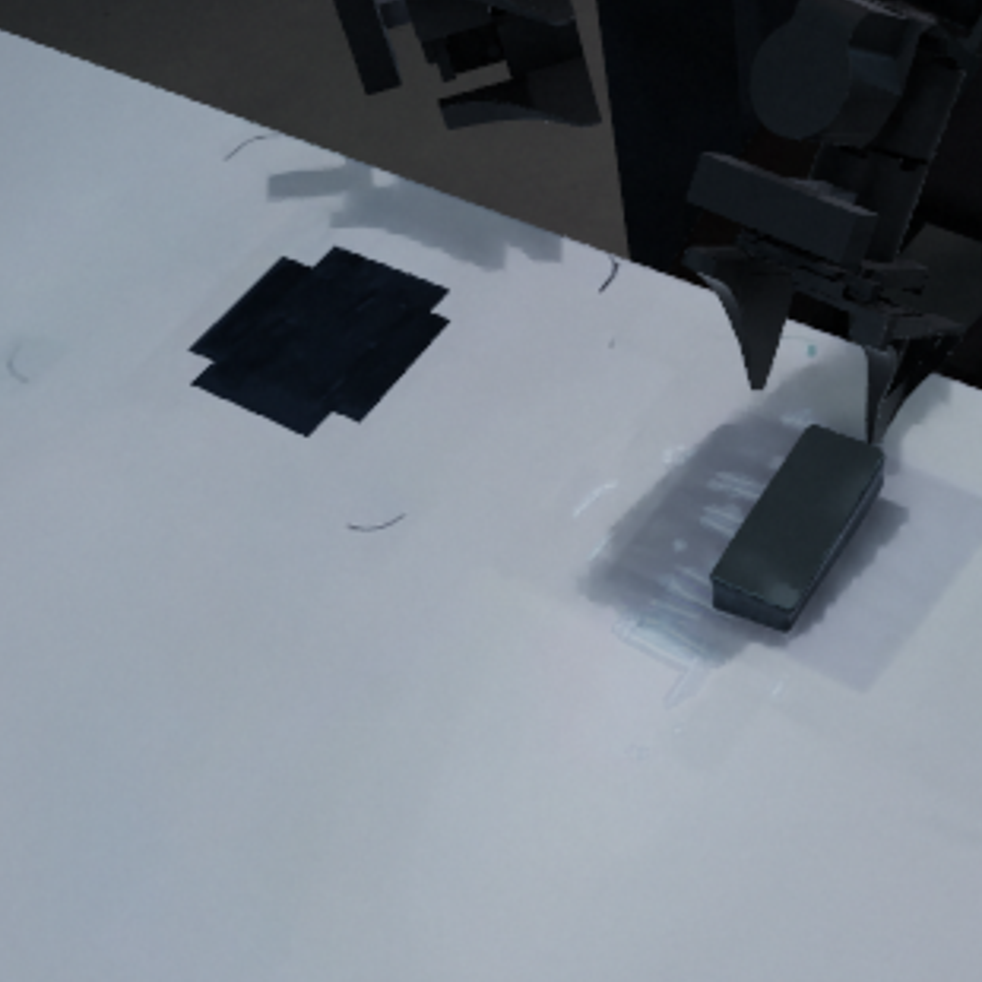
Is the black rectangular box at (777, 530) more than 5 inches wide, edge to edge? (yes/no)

No.

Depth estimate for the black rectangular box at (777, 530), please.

About 44.3 inches.

